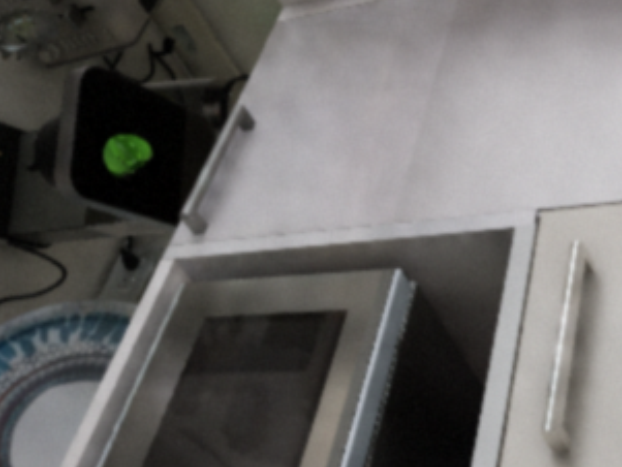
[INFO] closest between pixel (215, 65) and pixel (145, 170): Pixel (145, 170)
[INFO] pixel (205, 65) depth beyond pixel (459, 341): 0.870 metres
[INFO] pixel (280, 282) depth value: 0.943 metres
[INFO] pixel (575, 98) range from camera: 0.910 metres
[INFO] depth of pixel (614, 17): 0.962 metres
